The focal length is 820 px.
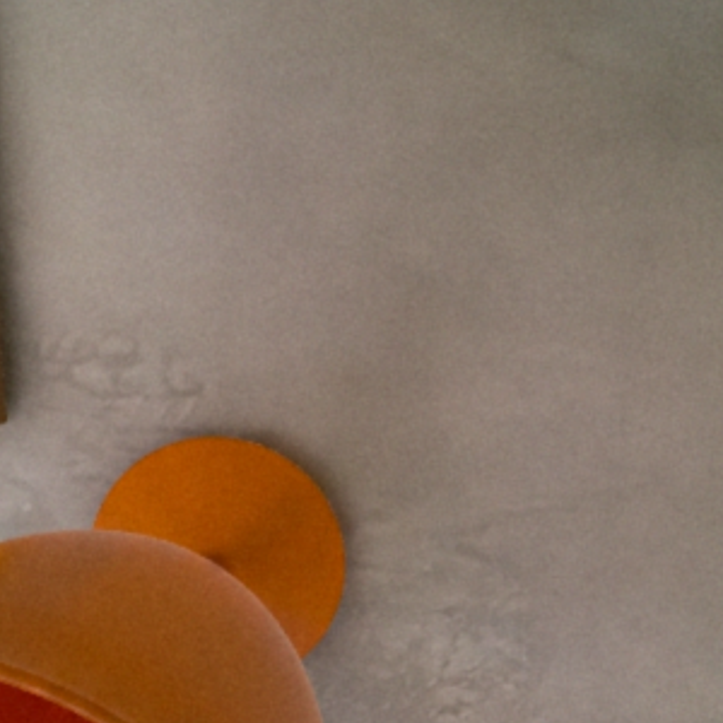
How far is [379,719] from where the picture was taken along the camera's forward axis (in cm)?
24.0

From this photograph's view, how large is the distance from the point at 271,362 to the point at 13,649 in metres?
0.167

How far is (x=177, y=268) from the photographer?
9.34 inches

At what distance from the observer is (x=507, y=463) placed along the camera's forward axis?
23.7cm

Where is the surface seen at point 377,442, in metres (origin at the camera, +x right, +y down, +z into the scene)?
(0.004, 0.024, 0.237)

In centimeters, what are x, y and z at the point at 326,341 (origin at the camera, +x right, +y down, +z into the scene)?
(-1.0, -0.6, 23.7)

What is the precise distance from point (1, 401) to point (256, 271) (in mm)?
84

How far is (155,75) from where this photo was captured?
0.773ft

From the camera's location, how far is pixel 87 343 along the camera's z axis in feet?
0.782

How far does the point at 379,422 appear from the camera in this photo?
0.237 metres

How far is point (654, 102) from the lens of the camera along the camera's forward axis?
232 millimetres

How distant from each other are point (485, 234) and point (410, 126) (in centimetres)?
3.6

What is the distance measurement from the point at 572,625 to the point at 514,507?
0.039 metres

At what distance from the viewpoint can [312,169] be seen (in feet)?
0.772

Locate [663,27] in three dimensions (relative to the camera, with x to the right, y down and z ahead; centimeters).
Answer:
(8.1, -8.9, 23.2)

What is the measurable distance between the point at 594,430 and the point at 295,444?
3.37 inches

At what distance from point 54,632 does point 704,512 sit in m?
0.204

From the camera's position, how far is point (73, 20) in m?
0.236
